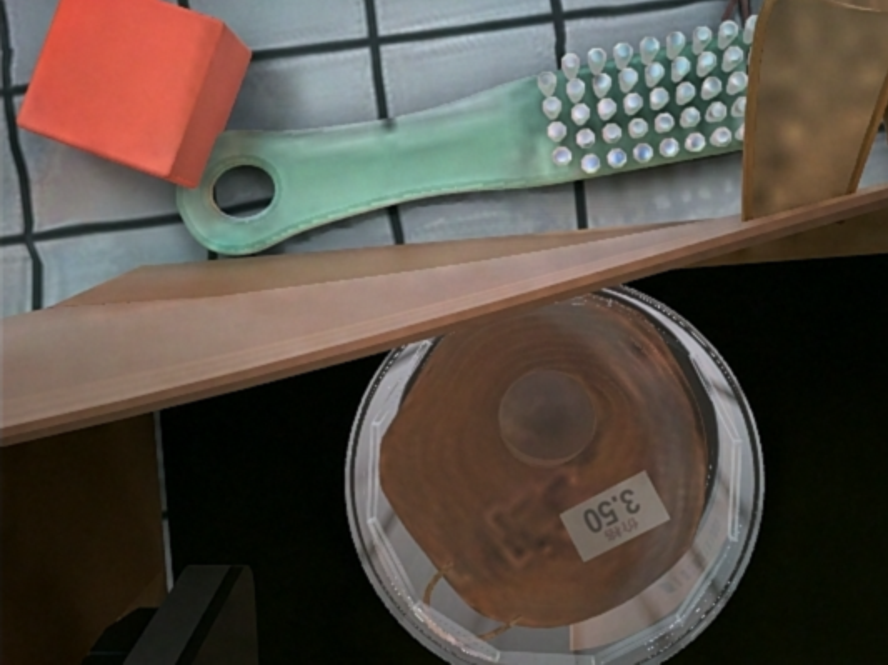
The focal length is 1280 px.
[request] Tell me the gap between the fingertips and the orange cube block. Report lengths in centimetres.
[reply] 19.1 cm
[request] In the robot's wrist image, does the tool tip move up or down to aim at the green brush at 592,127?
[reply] up
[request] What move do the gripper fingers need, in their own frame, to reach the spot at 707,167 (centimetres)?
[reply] 3.5 cm right, 3.6 cm up, 18.5 cm forward
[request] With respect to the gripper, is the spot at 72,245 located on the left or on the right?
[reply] left
